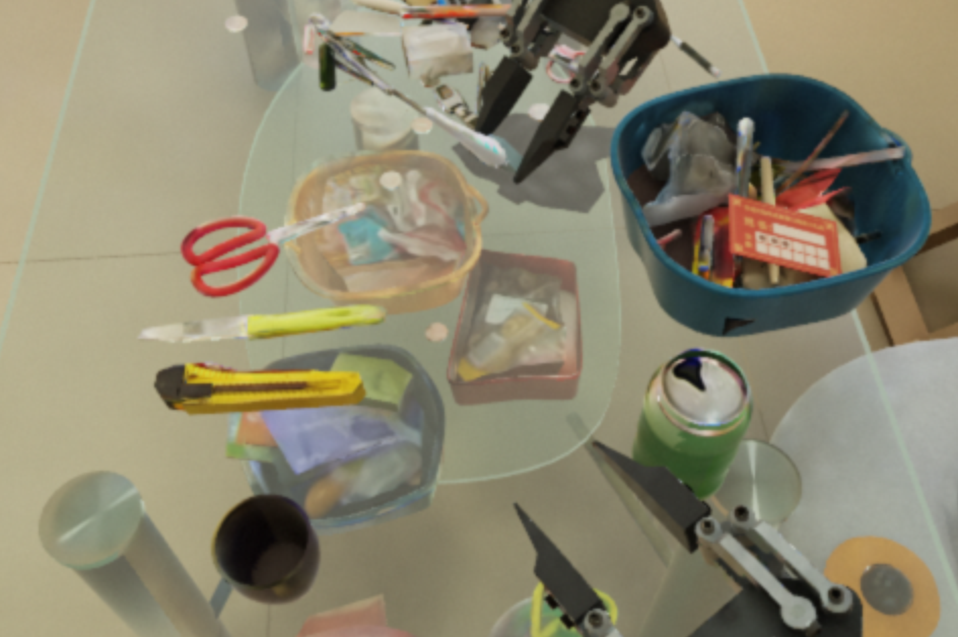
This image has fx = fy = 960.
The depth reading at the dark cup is 63.2 cm.
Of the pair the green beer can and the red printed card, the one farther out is the red printed card.
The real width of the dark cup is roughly 6.5 cm.
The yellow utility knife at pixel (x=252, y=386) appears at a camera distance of 69.8 cm.
